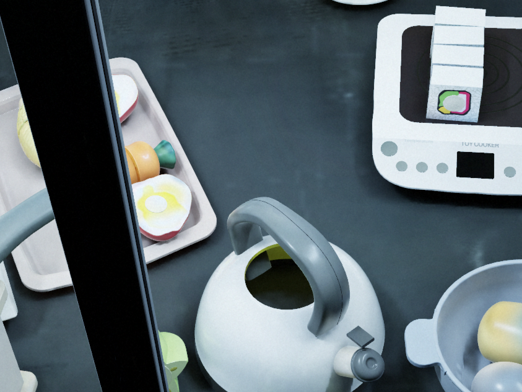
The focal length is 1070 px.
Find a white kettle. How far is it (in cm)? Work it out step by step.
Pixel: (276, 293)
Endpoints: (205, 287), (383, 347)
Apparent size = sqrt((383 - 205)**2 + (347 - 287)**2) = 188 px
True size ~ 12.0 cm
Distance from the camera = focal length * true size / apparent size = 1070 * 12.0 / 188 = 68.3 cm
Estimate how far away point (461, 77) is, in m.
0.773
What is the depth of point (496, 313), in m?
0.670
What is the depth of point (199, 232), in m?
0.771
